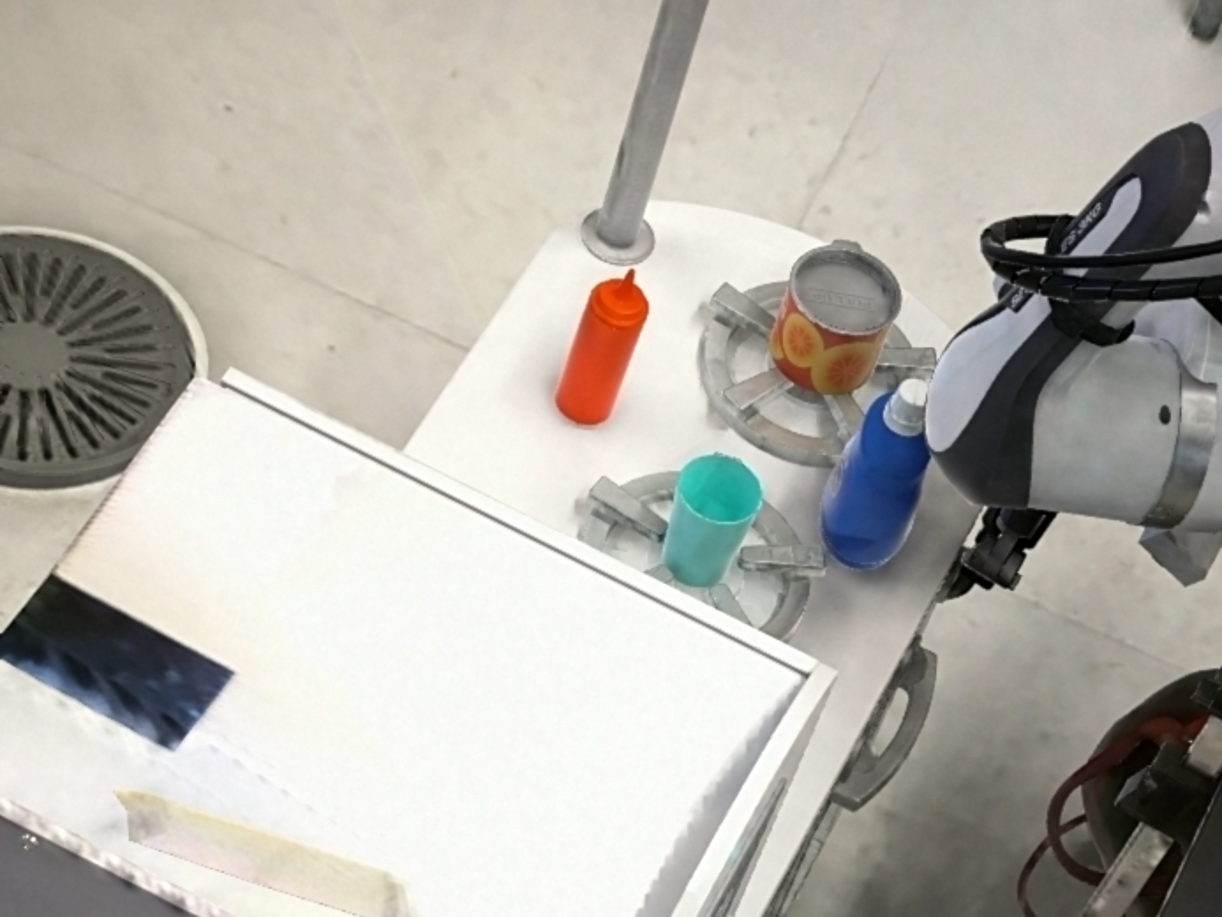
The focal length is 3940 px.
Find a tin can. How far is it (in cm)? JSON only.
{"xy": [831, 364], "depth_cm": 224.3}
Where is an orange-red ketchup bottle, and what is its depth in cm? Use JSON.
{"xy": [584, 388], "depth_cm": 222.3}
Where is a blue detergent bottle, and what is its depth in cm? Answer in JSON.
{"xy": [891, 496], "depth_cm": 217.7}
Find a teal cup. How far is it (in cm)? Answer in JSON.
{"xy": [713, 542], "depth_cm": 214.1}
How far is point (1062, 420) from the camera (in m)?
1.958
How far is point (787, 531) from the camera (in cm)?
222.0
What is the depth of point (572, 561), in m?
1.712
